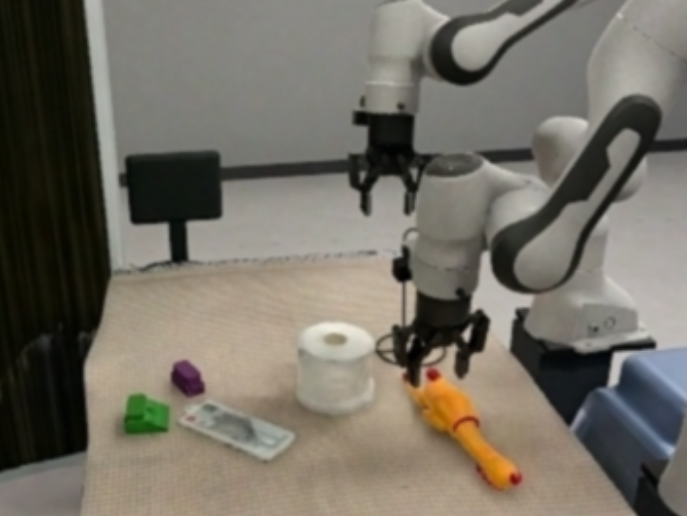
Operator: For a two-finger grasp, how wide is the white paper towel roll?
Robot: 0.12 metres
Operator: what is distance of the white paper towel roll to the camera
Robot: 1.29 metres
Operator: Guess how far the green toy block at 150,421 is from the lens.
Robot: 1.27 metres
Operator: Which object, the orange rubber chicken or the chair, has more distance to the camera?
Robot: The chair
